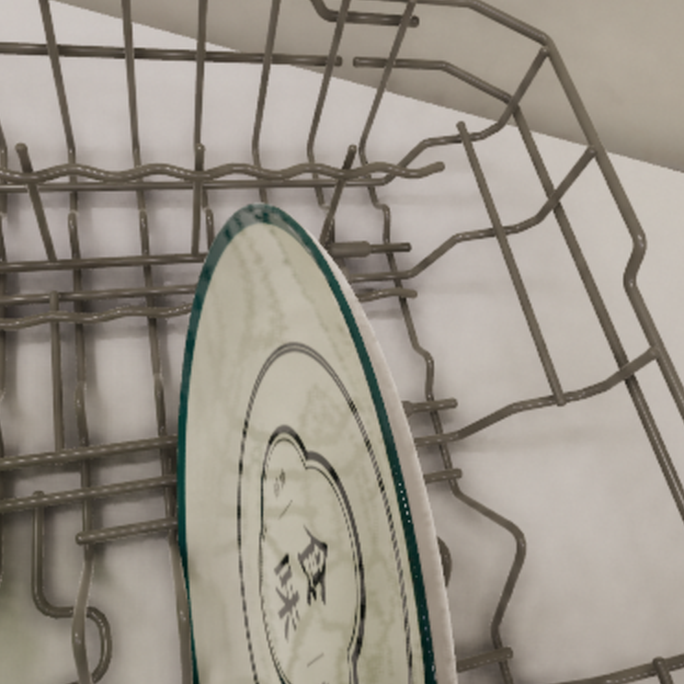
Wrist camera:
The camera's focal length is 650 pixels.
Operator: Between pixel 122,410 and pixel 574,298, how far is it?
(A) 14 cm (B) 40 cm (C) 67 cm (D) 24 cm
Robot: D
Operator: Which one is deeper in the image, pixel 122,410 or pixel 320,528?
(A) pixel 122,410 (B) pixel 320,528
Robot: A
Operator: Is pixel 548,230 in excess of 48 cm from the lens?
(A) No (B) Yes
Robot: A
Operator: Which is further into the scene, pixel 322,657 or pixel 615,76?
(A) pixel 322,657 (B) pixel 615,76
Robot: B
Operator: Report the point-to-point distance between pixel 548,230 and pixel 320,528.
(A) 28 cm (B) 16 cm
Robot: A
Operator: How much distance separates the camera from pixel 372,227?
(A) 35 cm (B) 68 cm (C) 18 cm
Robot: A
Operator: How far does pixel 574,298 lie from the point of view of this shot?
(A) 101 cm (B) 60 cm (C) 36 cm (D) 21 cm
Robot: C
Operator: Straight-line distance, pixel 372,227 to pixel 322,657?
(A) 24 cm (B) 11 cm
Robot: A
